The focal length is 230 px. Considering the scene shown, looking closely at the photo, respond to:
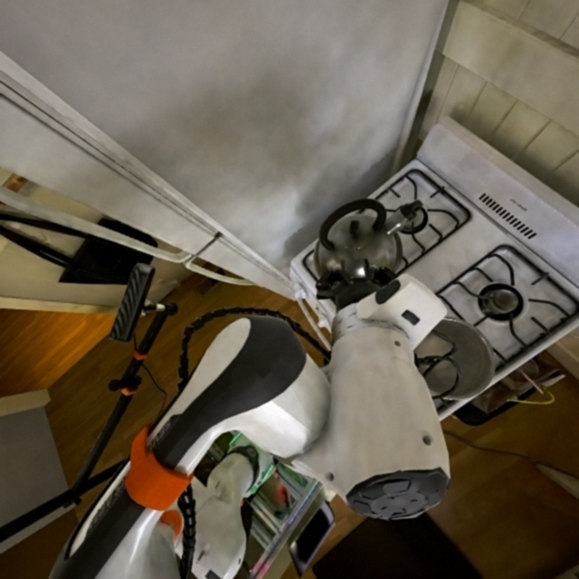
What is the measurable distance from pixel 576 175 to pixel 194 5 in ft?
2.65

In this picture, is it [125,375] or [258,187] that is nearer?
[258,187]

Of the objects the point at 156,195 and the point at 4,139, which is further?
the point at 156,195

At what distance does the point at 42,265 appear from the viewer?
119.8 centimetres

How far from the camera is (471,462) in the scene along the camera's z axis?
1.29 metres

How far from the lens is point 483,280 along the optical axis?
0.65 m

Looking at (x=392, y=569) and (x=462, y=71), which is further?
(x=392, y=569)

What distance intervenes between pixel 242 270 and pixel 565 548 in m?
2.03

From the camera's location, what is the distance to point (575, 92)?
0.43 metres

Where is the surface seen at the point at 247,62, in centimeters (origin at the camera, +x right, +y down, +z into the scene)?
(-5.8, -31.4, 32.5)

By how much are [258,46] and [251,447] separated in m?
0.96

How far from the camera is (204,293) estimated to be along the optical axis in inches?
76.28

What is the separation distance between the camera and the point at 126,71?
0.852ft

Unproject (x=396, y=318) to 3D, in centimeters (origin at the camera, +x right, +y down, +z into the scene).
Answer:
(11.4, 3.1, 24.9)

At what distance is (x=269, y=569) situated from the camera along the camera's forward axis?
82.1cm

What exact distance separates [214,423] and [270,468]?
0.79 m

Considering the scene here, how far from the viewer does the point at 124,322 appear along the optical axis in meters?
0.49
